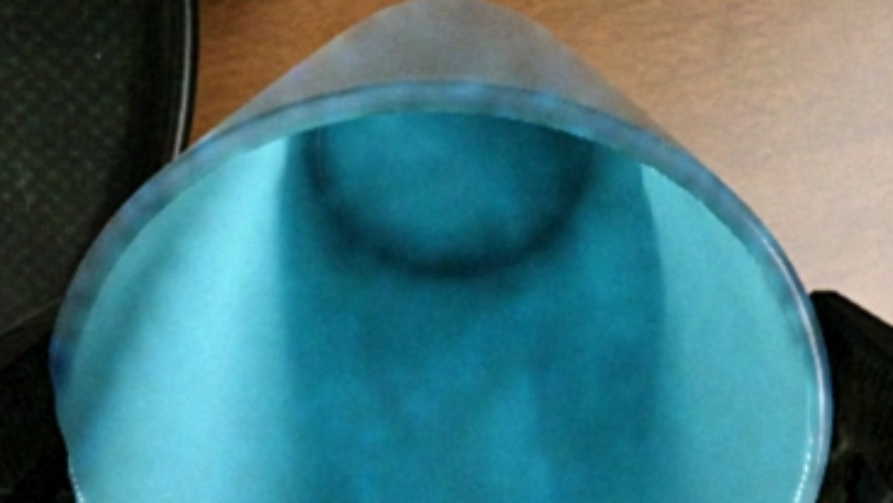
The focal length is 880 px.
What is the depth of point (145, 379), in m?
0.10
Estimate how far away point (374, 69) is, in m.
0.08
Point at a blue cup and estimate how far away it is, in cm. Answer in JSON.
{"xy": [303, 413], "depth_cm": 12.8}
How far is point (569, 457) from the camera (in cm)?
12.4
